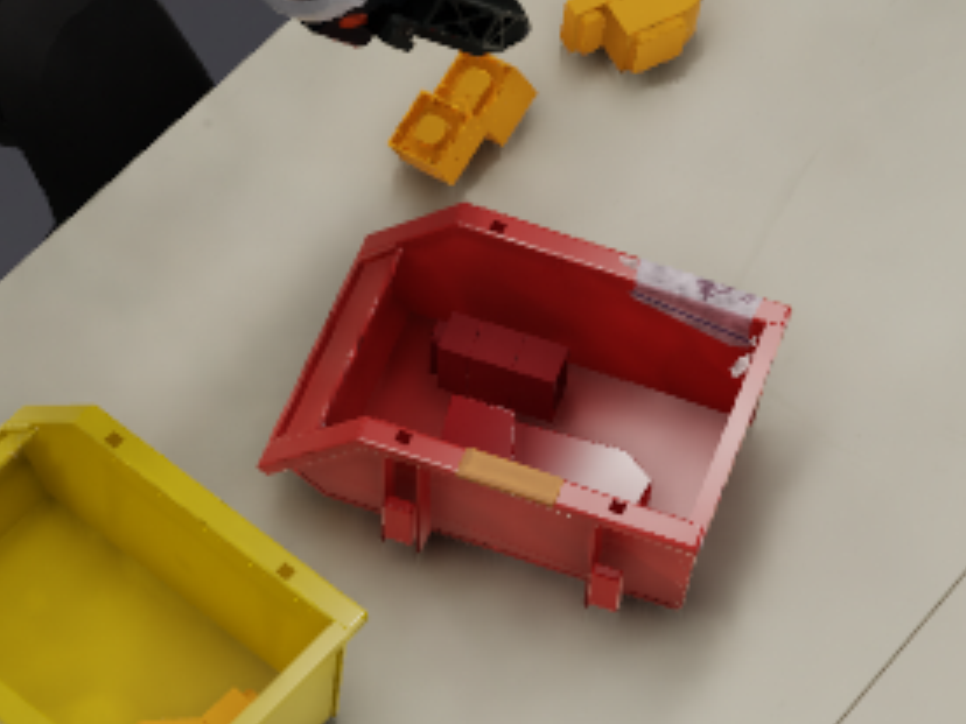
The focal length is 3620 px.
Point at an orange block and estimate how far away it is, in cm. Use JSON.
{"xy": [460, 113], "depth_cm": 154.6}
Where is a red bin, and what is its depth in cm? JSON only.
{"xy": [383, 442], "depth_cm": 140.6}
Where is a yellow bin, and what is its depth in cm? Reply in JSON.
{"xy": [47, 666], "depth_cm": 141.9}
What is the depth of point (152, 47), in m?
1.72
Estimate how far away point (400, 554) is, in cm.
146.8
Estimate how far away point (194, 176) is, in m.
1.55
